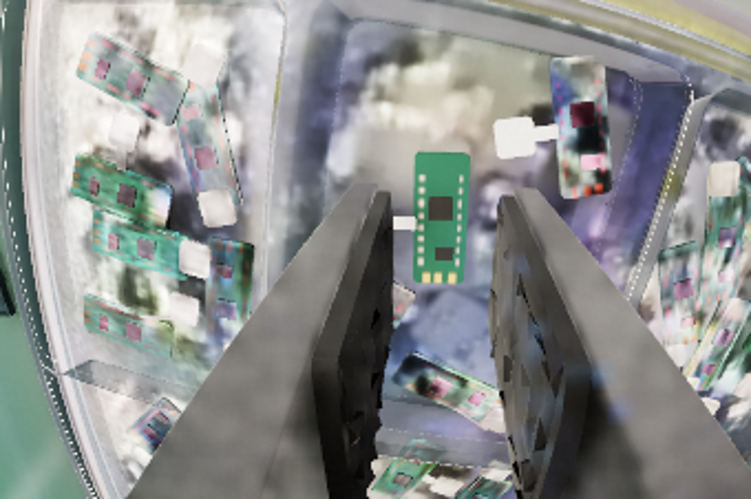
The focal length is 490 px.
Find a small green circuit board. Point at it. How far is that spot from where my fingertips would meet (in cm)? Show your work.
Where the fingertips would meet: pixel (442, 261), depth ≈ 7.9 cm
Small green circuit board: pixel (434, 257), depth ≈ 10.3 cm
Forward = object depth - fingertip depth = 10.3 - 7.9 = 2.4 cm
Right of the fingertips ≈ -0.2 cm
Down from the fingertips ≈ 0.0 cm
Total distance = √(forward² + right² + down²) = √(2.4² + (-0.2)² + 0.0²) = 2.4 cm
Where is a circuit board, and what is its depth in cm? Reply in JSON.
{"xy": [436, 374], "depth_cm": 11.5}
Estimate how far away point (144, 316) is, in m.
0.108
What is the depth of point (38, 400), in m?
0.163
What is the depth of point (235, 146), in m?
0.094
